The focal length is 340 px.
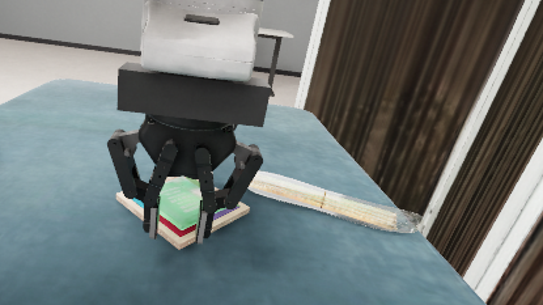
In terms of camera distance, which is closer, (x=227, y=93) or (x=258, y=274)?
(x=227, y=93)

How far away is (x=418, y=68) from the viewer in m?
1.162

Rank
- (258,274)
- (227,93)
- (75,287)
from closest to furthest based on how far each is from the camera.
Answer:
(227,93), (75,287), (258,274)

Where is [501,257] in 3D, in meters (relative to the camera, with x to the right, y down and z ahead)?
(0.409, 0.196, 0.753)

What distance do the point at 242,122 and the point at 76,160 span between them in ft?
1.183

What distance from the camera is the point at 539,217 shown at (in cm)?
71.0

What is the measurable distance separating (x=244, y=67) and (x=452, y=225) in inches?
41.24

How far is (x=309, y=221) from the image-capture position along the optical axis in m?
0.446

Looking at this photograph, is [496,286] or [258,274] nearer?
[258,274]

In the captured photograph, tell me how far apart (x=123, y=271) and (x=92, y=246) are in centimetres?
4.7

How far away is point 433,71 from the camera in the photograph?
3.824 ft

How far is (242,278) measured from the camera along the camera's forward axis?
325mm

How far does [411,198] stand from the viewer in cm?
132.6

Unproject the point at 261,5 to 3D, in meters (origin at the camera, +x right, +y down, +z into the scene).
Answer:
(-0.011, -0.102, 0.243)

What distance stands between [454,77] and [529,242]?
1.949ft

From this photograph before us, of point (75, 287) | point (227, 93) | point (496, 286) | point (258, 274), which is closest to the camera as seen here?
point (227, 93)

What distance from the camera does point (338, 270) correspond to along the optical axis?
0.373 metres

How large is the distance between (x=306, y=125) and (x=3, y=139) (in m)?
0.620

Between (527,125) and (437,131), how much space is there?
0.413 metres

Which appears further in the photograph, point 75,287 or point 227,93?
point 75,287

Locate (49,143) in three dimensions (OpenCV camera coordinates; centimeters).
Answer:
(-35.5, -1.5, 48.0)

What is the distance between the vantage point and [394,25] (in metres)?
1.120

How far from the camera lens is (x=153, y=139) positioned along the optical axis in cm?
27.2
